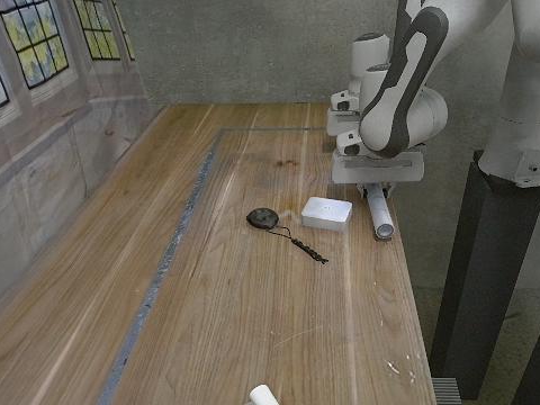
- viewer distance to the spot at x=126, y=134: 52 inches.
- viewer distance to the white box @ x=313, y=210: 37 inches.
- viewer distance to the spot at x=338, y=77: 58 inches.
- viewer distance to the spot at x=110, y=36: 48 inches.
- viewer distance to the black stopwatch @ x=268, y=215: 37 inches.
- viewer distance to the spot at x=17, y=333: 30 inches.
